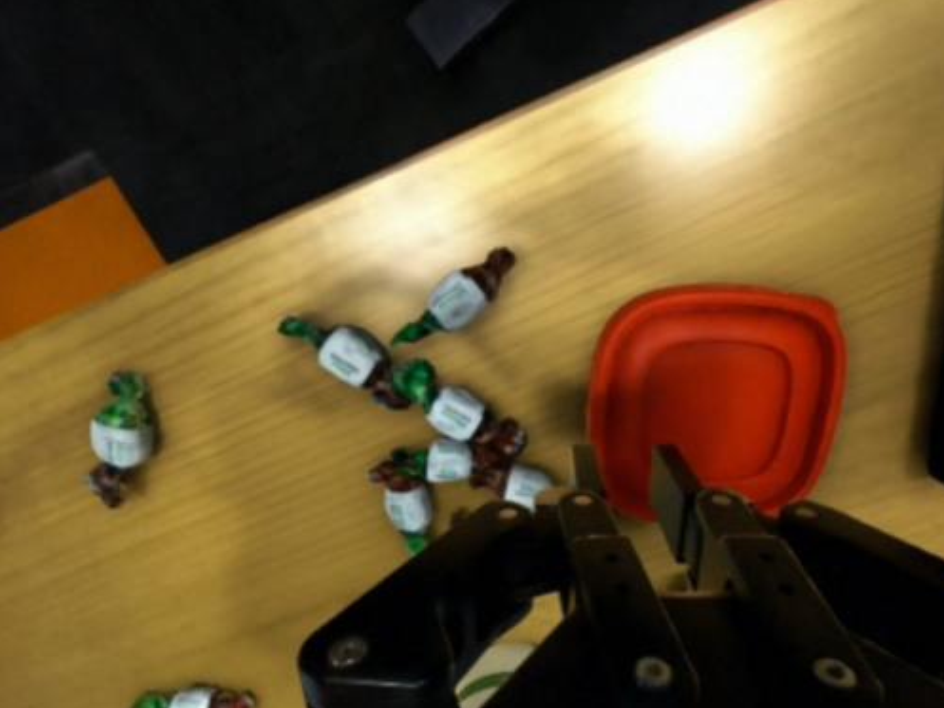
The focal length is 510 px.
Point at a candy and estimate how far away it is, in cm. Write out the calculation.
Position in the image: (348, 359)
Edge pixels: (337, 375), (368, 330)
Apparent size = √((368 − 337)² + (375 − 330)²) = 55 px
True size ≈ 2.3 cm
Distance = focal length × true size / apparent size = 510 × 2.3 / 55 = 21.3 cm
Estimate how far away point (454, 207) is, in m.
0.208
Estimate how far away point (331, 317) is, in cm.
22.2
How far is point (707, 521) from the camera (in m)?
0.119
